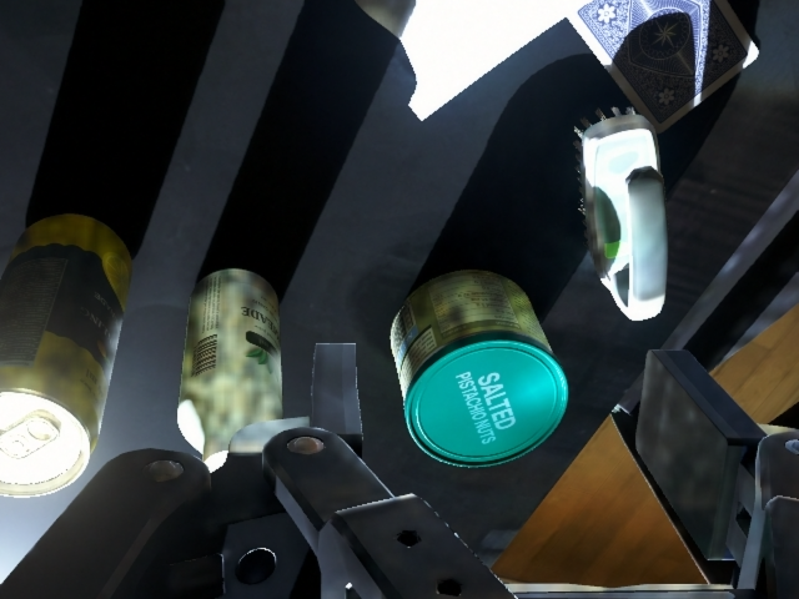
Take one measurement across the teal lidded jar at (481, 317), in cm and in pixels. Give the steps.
Physical size ≈ 8.1 cm
Edges: (392, 348), (530, 301)
Size in pixels = sqrt((530 - 392)^2 + (348 - 301)^2) = 146 px
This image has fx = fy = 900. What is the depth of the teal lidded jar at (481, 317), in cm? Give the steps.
Depth = focal length * physical size / size in pixels = 900 * 8.1 / 146 = 49.9 cm
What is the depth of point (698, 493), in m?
0.145
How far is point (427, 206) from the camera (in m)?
0.477
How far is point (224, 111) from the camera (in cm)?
43.3
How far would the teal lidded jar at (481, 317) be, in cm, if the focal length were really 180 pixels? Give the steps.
Depth = focal length * physical size / size in pixels = 180 * 8.1 / 146 = 10.0 cm
